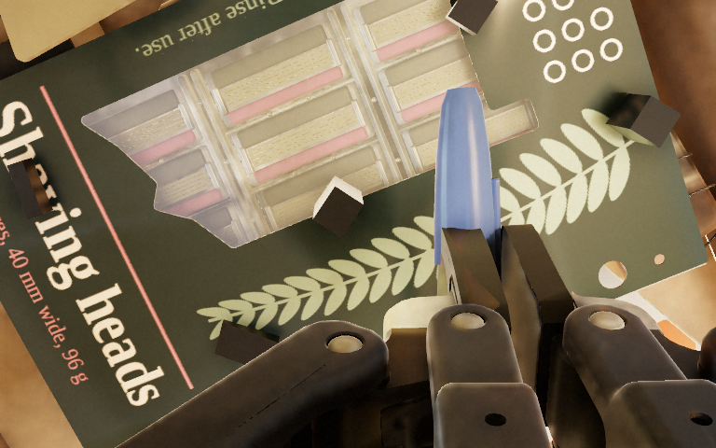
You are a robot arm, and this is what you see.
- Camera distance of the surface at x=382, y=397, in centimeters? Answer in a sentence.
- The z-distance from the camera to the surface at x=382, y=397 is 11.7 cm.
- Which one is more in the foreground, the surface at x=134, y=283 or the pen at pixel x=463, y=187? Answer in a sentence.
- Looking at the surface at x=134, y=283 and the pen at pixel x=463, y=187, what sits nearer the lens is the pen at pixel x=463, y=187.
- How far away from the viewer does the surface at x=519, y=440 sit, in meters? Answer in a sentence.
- The distance from the camera to the surface at x=519, y=440 is 0.091 m.
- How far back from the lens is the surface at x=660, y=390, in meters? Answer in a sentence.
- The range from the camera to the surface at x=660, y=390 is 0.100 m.
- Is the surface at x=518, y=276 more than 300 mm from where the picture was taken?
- no
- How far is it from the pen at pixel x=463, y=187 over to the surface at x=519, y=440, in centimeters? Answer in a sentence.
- The straight-line distance between the pen at pixel x=463, y=187 and the surface at x=519, y=440 is 7.5 cm.
